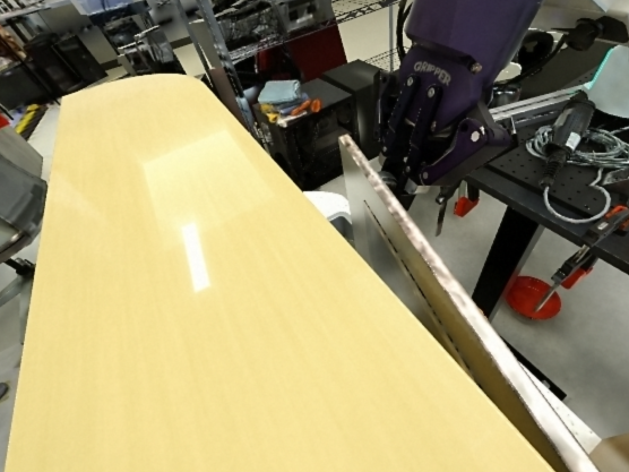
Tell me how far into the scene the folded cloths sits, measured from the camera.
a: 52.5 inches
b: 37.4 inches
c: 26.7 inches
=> a
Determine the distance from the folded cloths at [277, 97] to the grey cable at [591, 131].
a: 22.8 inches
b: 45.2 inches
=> b
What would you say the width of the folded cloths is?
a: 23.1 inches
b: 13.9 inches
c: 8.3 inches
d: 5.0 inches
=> c
